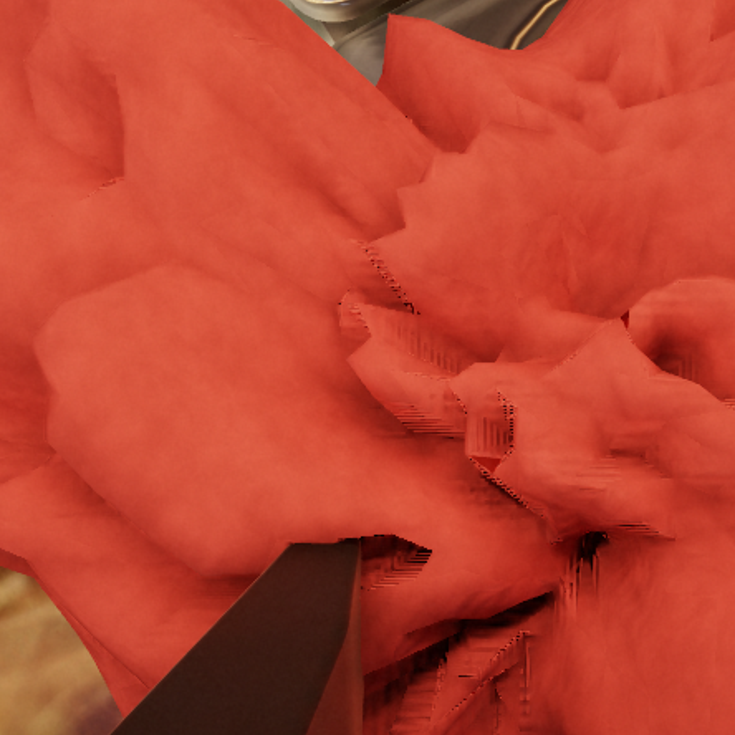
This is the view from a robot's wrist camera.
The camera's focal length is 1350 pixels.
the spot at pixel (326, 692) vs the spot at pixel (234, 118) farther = the spot at pixel (234, 118)
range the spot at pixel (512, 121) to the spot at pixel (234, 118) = 0.8 inches
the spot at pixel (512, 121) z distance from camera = 4.0 inches
